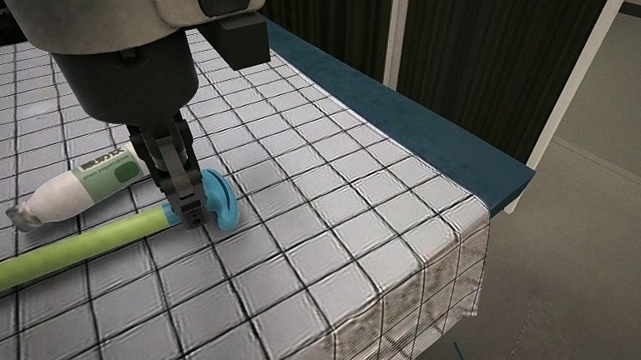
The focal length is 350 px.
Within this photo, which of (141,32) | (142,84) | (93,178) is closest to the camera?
(141,32)

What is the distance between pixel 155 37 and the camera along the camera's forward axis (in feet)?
0.61

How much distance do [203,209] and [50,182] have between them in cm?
13.7

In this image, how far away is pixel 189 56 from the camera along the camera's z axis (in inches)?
8.86

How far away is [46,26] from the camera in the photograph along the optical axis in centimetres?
16.6

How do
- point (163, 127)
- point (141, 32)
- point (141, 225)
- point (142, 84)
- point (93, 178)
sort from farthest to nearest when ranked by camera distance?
point (93, 178) > point (141, 225) > point (163, 127) > point (142, 84) > point (141, 32)

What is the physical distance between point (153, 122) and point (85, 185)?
6.10 inches

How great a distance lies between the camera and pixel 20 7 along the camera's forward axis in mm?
163

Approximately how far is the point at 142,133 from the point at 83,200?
0.15 metres

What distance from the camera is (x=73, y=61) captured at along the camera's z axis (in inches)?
7.30

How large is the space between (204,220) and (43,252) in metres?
0.12

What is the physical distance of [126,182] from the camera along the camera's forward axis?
0.34m

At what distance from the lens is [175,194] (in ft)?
0.74

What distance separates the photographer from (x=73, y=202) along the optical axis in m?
0.31

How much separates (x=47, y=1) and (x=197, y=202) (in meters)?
0.15

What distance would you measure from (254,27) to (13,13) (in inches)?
4.61

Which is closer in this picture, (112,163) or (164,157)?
(164,157)

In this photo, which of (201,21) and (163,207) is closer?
(201,21)

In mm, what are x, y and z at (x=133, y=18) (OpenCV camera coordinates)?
(-93, -80, 174)

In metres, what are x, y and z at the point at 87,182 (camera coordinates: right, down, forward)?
(-0.213, 0.002, 0.319)

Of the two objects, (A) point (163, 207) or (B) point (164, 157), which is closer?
(B) point (164, 157)

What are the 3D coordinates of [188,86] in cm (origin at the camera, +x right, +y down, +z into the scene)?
(-8.5, -6.0, 22.5)

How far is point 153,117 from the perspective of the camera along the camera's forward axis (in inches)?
8.46
